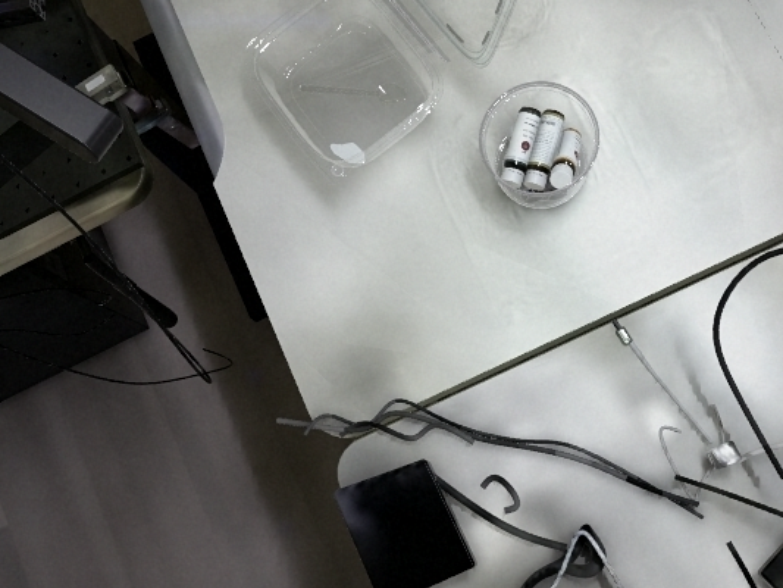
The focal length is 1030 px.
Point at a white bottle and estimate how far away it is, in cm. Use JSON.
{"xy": [520, 149], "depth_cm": 101.7}
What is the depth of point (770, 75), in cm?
105.2
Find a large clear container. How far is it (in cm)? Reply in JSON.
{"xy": [373, 25], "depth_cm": 110.3}
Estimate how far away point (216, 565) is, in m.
1.756
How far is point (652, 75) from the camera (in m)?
1.066
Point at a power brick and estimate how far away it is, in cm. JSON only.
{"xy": [397, 547], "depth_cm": 98.2}
